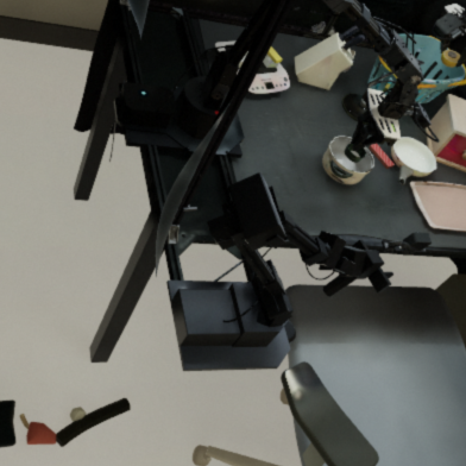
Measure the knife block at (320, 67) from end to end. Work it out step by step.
Actual size: about 13.8 cm
Edge pixels: (298, 81), (345, 53)
Size in pixels = sqrt((345 - 298)^2 + (81 - 53)^2) = 55 px
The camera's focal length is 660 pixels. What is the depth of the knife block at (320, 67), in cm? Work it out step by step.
Distance from the camera = focal length * actual size / size in pixels = 660 * 13.8 / 55 = 165.6 cm
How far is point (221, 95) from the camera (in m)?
1.394
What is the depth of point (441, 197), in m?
1.667
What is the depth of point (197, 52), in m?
1.675
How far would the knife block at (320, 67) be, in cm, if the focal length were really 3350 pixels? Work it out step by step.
Distance from the camera = focal length * actual size / size in pixels = 3350 * 13.8 / 55 = 840.5 cm
